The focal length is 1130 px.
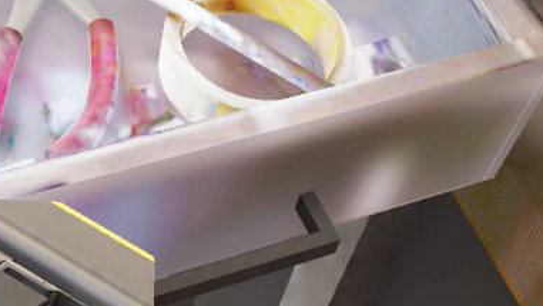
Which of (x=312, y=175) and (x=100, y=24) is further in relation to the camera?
(x=100, y=24)

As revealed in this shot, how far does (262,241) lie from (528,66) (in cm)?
12.5

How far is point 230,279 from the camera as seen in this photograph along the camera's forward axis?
1.383ft

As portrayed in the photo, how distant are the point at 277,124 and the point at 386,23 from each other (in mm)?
160

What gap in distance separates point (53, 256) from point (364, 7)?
0.287 meters

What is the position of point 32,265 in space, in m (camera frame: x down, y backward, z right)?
(0.030, -0.294, -0.063)

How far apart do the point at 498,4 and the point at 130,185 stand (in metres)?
0.179

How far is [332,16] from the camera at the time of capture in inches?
19.86

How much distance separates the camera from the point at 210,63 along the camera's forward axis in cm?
50.2

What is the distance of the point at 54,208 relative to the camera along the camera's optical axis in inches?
12.76

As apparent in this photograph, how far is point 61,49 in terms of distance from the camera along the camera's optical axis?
1.616 feet

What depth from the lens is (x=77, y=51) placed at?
19.44 inches

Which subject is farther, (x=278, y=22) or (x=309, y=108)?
(x=278, y=22)

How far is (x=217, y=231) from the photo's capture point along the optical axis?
44.0 centimetres

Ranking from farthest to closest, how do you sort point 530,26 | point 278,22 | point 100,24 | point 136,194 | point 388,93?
point 278,22 > point 100,24 > point 530,26 > point 388,93 > point 136,194

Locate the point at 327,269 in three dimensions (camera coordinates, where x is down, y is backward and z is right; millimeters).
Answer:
(77, -754, 37)

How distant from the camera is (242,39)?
1.559 feet

